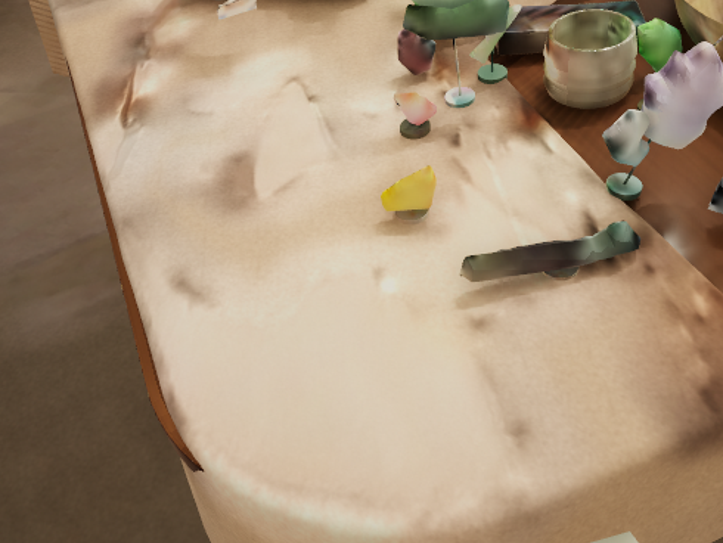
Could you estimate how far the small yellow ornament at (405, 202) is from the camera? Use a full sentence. As far as I can tell, the small yellow ornament at (405, 202) is 0.568 metres from the camera.
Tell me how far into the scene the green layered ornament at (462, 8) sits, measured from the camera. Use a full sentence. The green layered ornament at (462, 8) lies at roughly 0.601 metres from the camera.
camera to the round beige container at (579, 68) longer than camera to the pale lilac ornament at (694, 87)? Yes
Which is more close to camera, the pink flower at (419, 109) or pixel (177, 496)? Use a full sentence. In the comparison between the pink flower at (419, 109) and pixel (177, 496), the closer to the camera is the pink flower at (419, 109).
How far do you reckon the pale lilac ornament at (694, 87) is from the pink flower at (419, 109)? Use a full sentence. Measured in 3D, the distance from the pale lilac ornament at (694, 87) to the pink flower at (419, 109) is 0.201 metres.
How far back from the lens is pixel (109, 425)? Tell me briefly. Pixel (109, 425) has a depth from the camera of 1.477 metres.
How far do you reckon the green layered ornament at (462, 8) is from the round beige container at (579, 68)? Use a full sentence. In the real scene, the green layered ornament at (462, 8) and the round beige container at (579, 68) are separated by 0.098 metres, point to point.
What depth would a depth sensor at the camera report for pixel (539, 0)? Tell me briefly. Pixel (539, 0) is at a depth of 0.753 metres.
